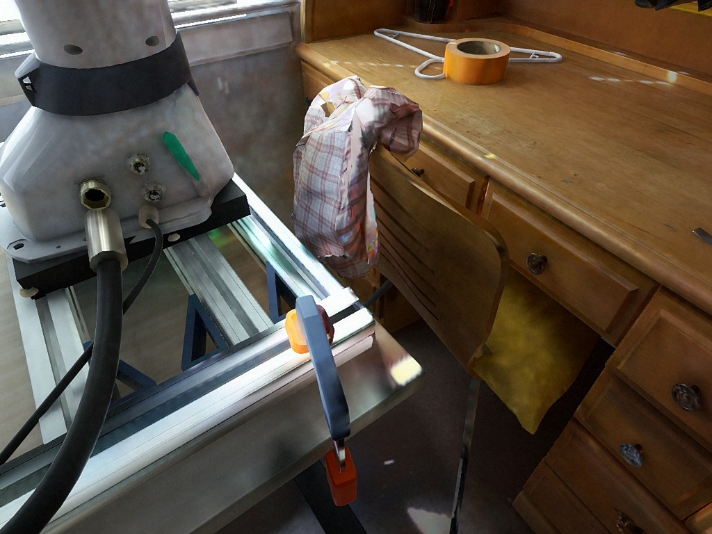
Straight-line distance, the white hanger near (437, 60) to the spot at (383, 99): 17 inches.
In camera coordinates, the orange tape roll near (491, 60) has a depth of 30 inches.
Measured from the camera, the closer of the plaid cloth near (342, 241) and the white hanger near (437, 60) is the plaid cloth.
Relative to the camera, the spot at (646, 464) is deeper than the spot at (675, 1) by 9 inches.
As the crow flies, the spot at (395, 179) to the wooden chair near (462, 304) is 7 inches.
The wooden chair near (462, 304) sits 21 inches from the camera.
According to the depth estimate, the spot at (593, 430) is 25 inches from the camera.
